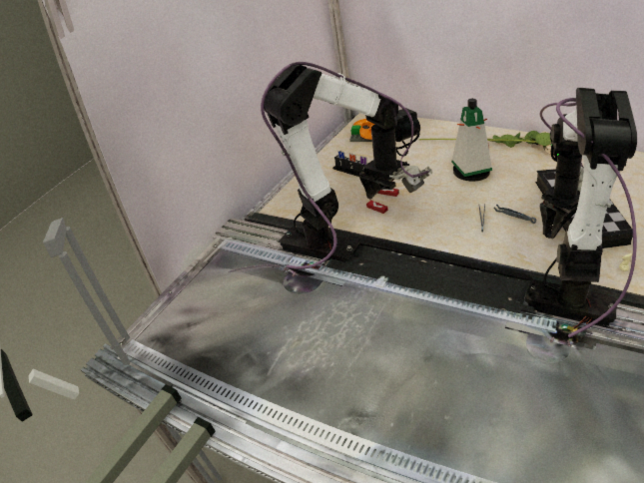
Q: Quick one: the spot at pixel (259,379) or the spot at pixel (399,275), which is farther out from the camera?
A: the spot at pixel (399,275)
Q: what depth is the spot at pixel (437,169) at
A: 1.456m
Q: does the spot at pixel (116,155) exceed 0.5m in distance from the camera
A: yes
Q: Give me the direct distance from the spot at pixel (116,155) to the spot at pixel (259,379).
A: 0.565m
Q: Give me the depth of the spot at pixel (399,268).
A: 1.118m
